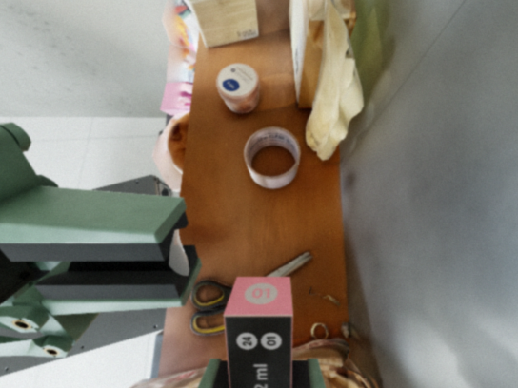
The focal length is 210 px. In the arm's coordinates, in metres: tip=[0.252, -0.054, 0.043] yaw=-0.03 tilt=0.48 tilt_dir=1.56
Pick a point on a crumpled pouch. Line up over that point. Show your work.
Crumpled pouch: at (331, 125)
Going straight down, the gripper lands at: (265, 376)
Gap right in the image ≈ 0.070 m
Gap up in the image ≈ 0.212 m
Image right, in the arm's axes = (cos(yaw), sin(yaw)) = (cos(-0.03), sin(-0.03)) = (1.000, -0.030)
Image up, in the arm's axes = (-sin(yaw), cos(yaw)) = (0.030, 1.000)
Move = gap right * image right + gap up * image up = 0.070 * (1.000, -0.030) + 0.212 * (0.030, 1.000) = (0.076, 0.210) m
New position = tip + move = (0.252, -0.054) + (0.076, 0.210) = (0.328, 0.156) m
Distance to move = sqrt(0.076^2 + 0.210^2) = 0.223 m
Lined up before the move (within 0.02 m)? 0.223 >= 0.02, so no
